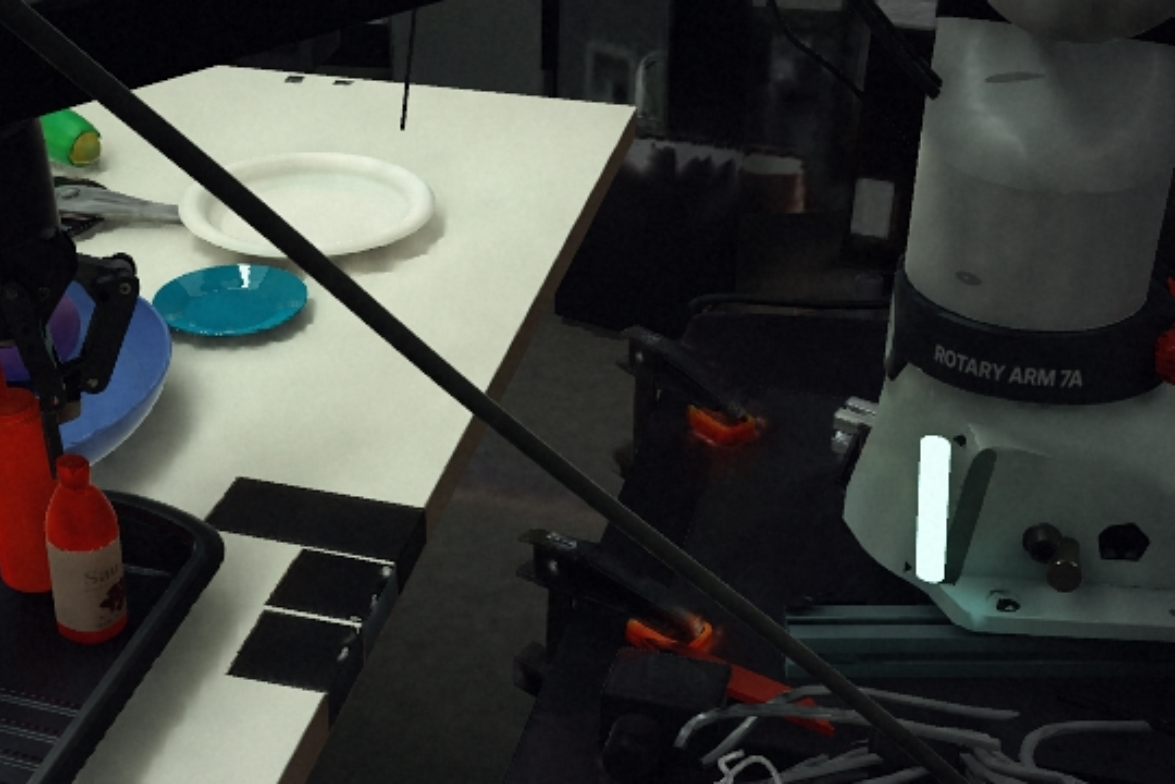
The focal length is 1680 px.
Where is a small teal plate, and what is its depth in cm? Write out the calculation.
Position in the image: (236, 310)
Endpoints: (152, 299), (306, 299)
Size in pixels = 306 - 152 = 154 px
Real size ≈ 9.8 cm
Depth = focal length · real size / size in pixels = 1680 · 9.8 / 154 = 106.9 cm
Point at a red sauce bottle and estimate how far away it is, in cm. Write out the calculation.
Position in the image: (96, 615)
Endpoints: (48, 552), (119, 544)
Size in pixels = √((119 - 48)² + (552 - 544)²) = 71 px
Real size ≈ 3.2 cm
Depth = focal length · real size / size in pixels = 1680 · 3.2 / 71 = 75.7 cm
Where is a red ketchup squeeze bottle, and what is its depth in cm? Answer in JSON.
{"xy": [3, 412], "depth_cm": 75.7}
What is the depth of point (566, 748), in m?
0.784
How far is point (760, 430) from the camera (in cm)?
100.6
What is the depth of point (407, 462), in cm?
91.9
